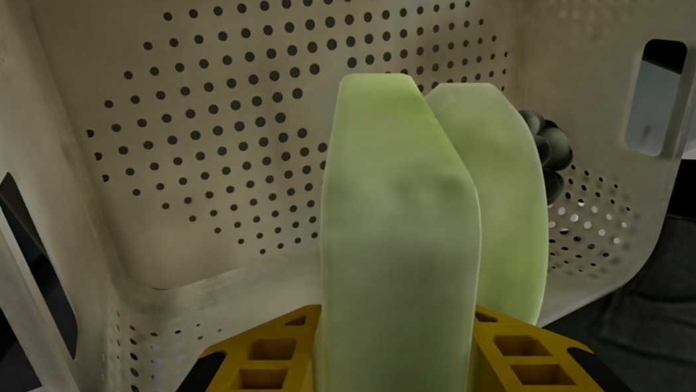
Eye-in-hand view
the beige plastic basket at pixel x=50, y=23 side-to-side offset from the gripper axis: 16.5 centimetres to the left
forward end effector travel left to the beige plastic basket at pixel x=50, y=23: 14.7 centimetres
